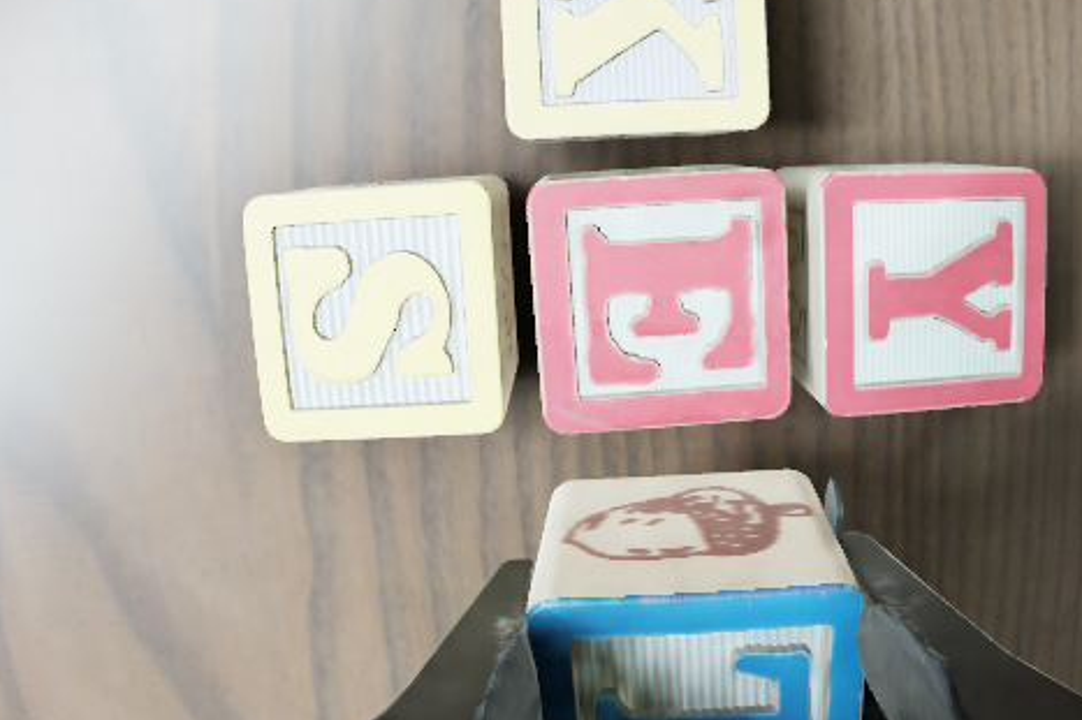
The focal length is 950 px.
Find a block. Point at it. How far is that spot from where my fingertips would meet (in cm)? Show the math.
Where the fingertips would meet: at (687, 596), depth ≈ 9.8 cm
Block: at (413, 313), depth ≈ 10.9 cm
Ahead = object depth − fingertip depth = 10.9 − 9.8 = 1.1 cm
Right of the fingertips ≈ -3.2 cm
Down from the fingertips ≈ -3.0 cm
Straight-line distance = √(ahead² + right² + down²) = √(1.1² + (-3.2)² + (-3.0)²) = 4.5 cm
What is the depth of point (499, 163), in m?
0.135
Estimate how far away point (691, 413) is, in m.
0.113
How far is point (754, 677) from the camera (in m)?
0.081
